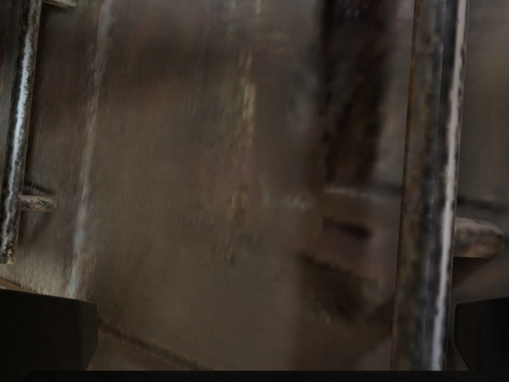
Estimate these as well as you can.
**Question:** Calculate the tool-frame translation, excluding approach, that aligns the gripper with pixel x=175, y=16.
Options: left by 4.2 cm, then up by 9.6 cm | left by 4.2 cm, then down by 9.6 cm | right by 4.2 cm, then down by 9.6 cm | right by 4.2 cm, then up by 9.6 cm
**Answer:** left by 4.2 cm, then up by 9.6 cm

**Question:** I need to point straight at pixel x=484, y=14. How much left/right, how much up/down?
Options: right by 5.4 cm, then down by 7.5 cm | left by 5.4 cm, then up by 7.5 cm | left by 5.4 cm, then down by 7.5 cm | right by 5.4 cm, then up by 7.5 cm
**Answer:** right by 5.4 cm, then up by 7.5 cm

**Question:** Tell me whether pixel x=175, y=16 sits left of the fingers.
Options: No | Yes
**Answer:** Yes

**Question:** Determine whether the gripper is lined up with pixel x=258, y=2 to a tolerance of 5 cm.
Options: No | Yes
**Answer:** No

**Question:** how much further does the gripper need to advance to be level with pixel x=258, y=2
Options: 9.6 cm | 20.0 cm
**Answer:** 9.6 cm

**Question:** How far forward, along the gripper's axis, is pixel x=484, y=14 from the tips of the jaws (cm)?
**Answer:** 1.8 cm

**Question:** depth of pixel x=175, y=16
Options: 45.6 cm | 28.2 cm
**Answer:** 28.2 cm

